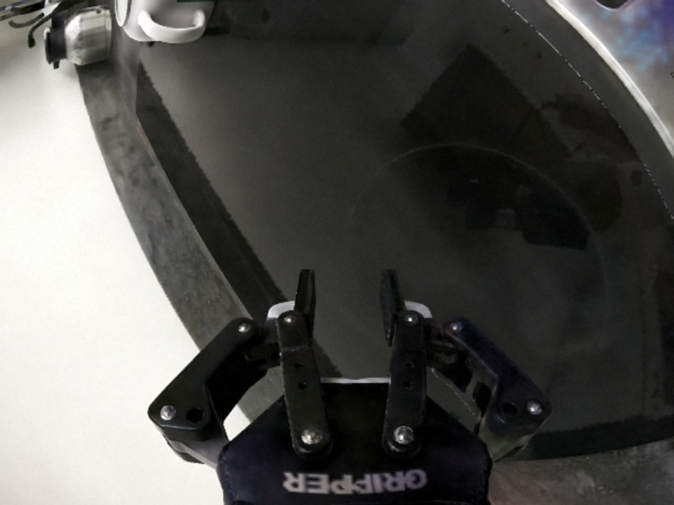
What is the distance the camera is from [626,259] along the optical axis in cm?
12.4

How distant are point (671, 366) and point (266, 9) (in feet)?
1.28

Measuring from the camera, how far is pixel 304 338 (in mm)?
121

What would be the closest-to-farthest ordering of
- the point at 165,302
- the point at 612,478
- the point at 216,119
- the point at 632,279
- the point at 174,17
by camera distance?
the point at 632,279, the point at 612,478, the point at 174,17, the point at 216,119, the point at 165,302

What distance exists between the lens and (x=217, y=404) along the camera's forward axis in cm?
11.3

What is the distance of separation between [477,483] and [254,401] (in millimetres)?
489

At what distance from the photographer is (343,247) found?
0.915ft

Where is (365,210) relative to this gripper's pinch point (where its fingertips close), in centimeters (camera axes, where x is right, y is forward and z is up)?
(1.6, 6.6, 4.8)

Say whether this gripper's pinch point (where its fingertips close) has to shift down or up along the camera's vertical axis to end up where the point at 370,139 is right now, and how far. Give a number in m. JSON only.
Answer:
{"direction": "up", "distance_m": 0.094}

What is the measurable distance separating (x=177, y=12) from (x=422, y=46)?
0.842ft

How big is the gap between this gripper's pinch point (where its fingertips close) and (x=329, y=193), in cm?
10.9

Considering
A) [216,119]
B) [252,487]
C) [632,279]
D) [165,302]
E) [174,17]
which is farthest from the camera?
[165,302]

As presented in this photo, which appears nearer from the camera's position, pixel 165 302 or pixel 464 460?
pixel 464 460

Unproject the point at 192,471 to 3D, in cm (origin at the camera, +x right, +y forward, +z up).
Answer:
(-23.3, 40.7, -35.3)

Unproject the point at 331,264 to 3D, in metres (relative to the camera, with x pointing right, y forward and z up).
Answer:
(-0.005, 0.301, -0.011)

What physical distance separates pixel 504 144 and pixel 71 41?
0.95 meters

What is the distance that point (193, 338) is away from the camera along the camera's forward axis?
0.49 m

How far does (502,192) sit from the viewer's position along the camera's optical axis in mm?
164

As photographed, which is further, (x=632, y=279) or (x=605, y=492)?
(x=605, y=492)

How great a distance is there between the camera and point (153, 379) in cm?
45.1

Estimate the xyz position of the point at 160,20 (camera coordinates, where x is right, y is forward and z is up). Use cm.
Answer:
(-17.7, 23.6, 23.3)

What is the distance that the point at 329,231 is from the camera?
284 mm

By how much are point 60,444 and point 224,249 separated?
0.43m

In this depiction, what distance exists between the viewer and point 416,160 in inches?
7.69

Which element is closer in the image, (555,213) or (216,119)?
(555,213)

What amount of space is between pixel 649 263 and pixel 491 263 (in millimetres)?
98

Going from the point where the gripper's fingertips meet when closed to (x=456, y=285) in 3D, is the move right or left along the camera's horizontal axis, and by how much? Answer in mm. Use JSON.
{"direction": "right", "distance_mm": 76}
